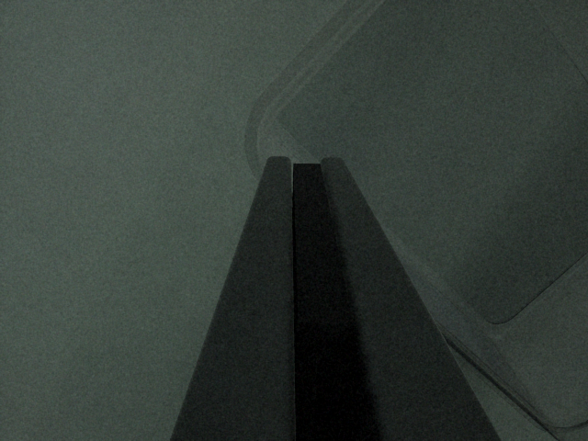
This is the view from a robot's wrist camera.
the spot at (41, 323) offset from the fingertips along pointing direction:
11 cm
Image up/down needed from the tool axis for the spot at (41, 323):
down
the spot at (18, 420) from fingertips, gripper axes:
left by 13 cm, down by 14 cm, forward by 11 cm
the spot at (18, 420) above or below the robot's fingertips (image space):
below
